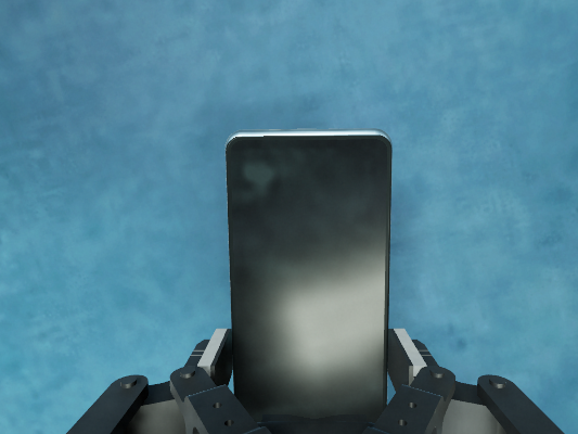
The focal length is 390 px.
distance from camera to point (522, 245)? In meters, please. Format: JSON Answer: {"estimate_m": 0.235}
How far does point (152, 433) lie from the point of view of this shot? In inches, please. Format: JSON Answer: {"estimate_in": 5.2}
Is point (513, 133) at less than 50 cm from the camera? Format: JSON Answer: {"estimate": true}
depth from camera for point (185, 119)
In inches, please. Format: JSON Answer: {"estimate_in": 9.2}
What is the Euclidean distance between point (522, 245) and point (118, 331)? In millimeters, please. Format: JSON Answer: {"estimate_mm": 257}
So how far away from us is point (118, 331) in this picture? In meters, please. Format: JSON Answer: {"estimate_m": 0.252}
